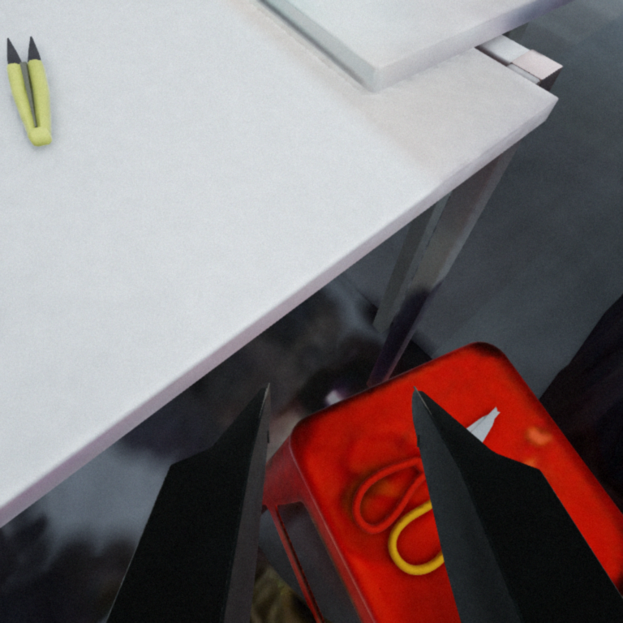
three-part fingertip move to the yellow thread snips:
left 170 mm, up 76 mm, forward 190 mm
three-part fingertip move to the point at (x=394, y=586):
right 68 mm, down 318 mm, forward 177 mm
three-part fingertip move to the point at (x=27, y=130):
left 161 mm, up 58 mm, forward 167 mm
